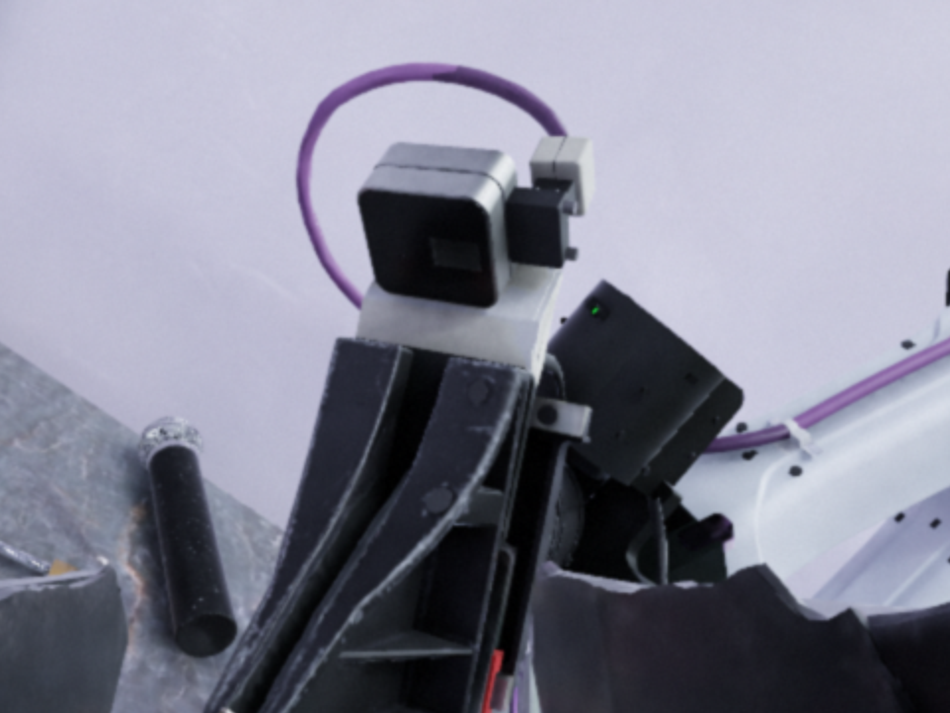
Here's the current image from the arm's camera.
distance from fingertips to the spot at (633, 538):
279 millimetres
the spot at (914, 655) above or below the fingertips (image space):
below
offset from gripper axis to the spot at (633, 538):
right 108 millimetres / down 170 millimetres
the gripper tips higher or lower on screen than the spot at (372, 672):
higher
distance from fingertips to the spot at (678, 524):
307 millimetres
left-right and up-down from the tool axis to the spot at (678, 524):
right 131 millimetres / down 179 millimetres
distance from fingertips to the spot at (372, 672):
150 millimetres
